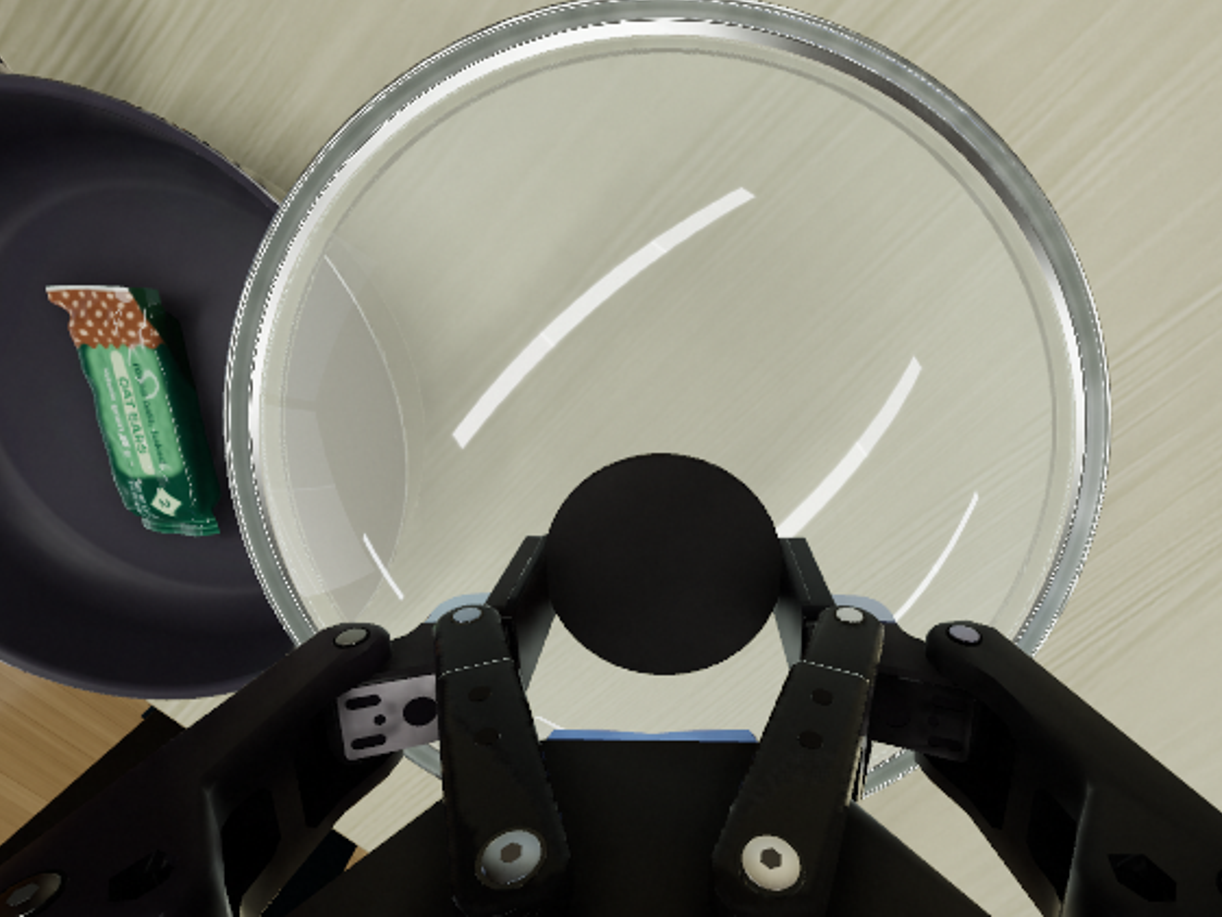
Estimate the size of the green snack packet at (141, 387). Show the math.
Physical size ≈ 12.8 cm
Opposite edges: (105, 285), (194, 535)
Apparent size = √((194 − 105)² + (535 − 285)²) = 265 px
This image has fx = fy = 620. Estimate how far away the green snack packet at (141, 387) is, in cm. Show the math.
Distance from the camera = focal length × physical size / apparent size = 620 × 12.8 / 265 = 29.9 cm
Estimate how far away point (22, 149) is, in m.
0.275
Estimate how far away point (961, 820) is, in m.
0.406
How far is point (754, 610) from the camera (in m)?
0.150
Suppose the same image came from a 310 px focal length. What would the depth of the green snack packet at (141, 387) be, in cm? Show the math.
Distance from the camera = focal length × physical size / apparent size = 310 × 12.8 / 265 = 15.0 cm
